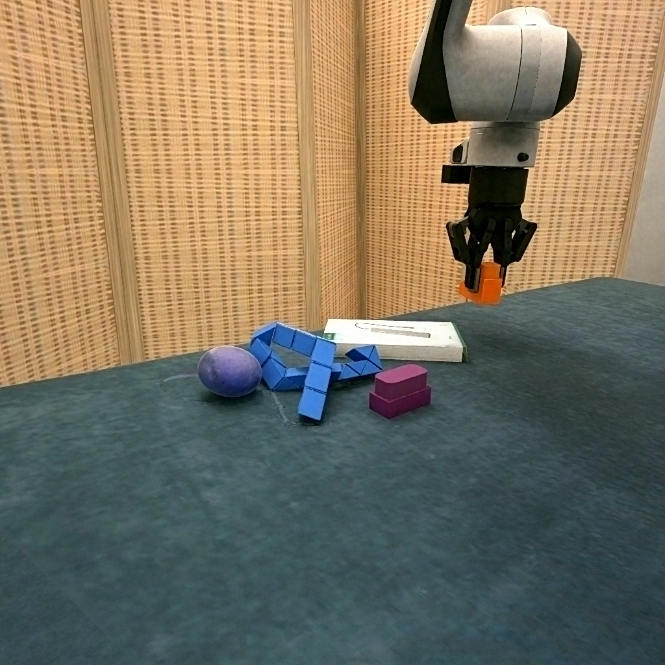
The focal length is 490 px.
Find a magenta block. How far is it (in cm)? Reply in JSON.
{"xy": [408, 386], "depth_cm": 51.7}
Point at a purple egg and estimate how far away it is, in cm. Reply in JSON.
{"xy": [243, 370], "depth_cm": 53.3}
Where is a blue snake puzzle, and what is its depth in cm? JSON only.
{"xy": [267, 358], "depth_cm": 59.4}
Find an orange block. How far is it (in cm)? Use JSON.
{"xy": [486, 288], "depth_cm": 70.3}
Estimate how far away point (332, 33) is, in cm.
136.4
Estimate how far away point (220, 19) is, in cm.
110.9
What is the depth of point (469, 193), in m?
0.680
